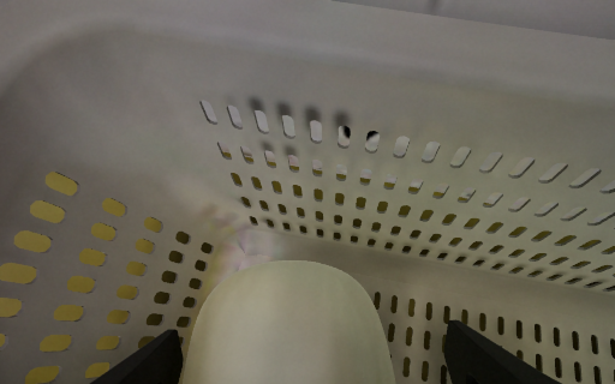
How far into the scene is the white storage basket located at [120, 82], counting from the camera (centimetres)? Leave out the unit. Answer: 8.6
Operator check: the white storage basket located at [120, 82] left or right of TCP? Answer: left
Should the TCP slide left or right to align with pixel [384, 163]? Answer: right
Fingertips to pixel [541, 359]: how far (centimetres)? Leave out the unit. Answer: 10.4
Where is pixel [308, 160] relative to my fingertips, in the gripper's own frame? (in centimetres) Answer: 0.1 left, then 5.5 up, then 1.4 forward
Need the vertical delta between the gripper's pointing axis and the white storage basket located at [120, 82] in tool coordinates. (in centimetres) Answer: 7.8 up
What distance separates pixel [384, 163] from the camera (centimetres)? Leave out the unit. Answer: 9.5
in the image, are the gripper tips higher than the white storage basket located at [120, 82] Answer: no
